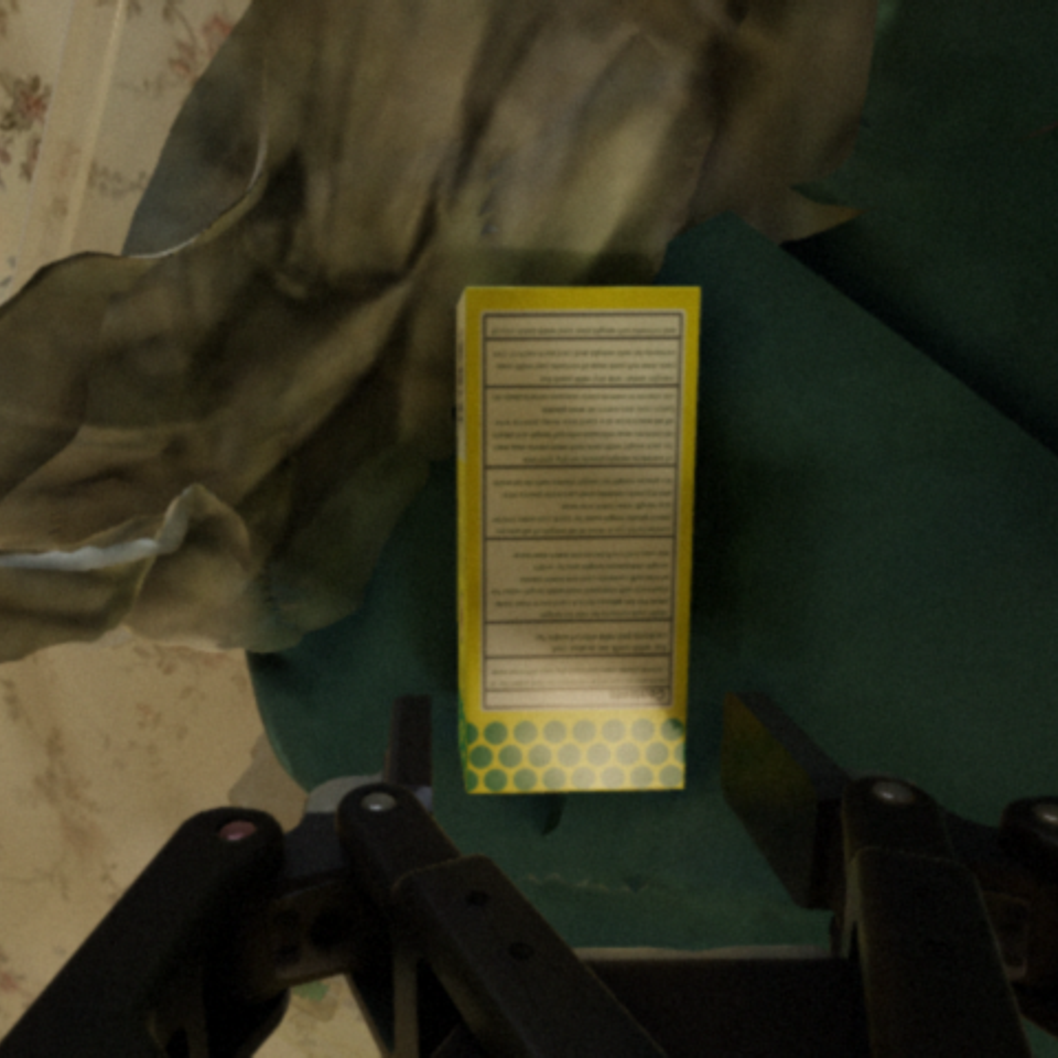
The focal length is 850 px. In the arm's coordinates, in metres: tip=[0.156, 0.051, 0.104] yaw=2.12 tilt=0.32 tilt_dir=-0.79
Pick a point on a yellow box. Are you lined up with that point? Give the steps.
Yellow box: at (569, 578)
Spot straight below the gripper: (575, 719)
Gap right in the picture: about -0.002 m
Gap up in the picture: about 0.028 m
Picture right, in the arm's axes = (cos(yaw), sin(yaw)) = (cos(2.12), sin(2.12)) = (-0.522, 0.853)
Picture up, in the arm's axes = (-sin(yaw), cos(yaw)) = (-0.853, -0.522)
Move = gap right * picture right + gap up * picture up = -0.002 * (-0.522, 0.853) + 0.028 * (-0.853, -0.522) = (-0.023, -0.016) m
New position = tip + move = (0.156, 0.051) + (-0.023, -0.016) = (0.133, 0.035) m
Length of the move = sqrt((-0.023)^2 + (-0.016)^2) = 0.028 m
Lined up (within 0.02 m)? 0.028 >= 0.02, so no
